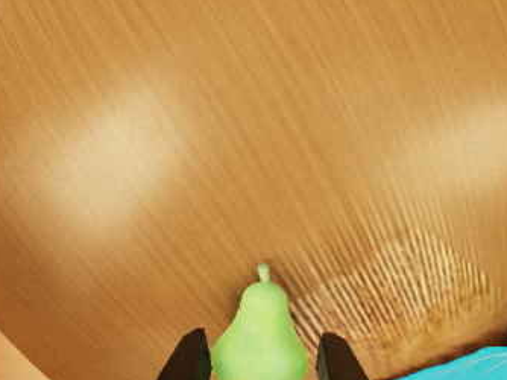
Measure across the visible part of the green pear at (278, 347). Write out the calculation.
Real span ≈ 3.6 cm
Edge pixels: (232, 321), (308, 364)
Span in pixels = √((308 − 232)² + (364 − 321)²) = 87 px
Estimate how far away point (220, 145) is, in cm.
11.2
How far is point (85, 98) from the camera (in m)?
0.102
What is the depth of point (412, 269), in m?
0.136
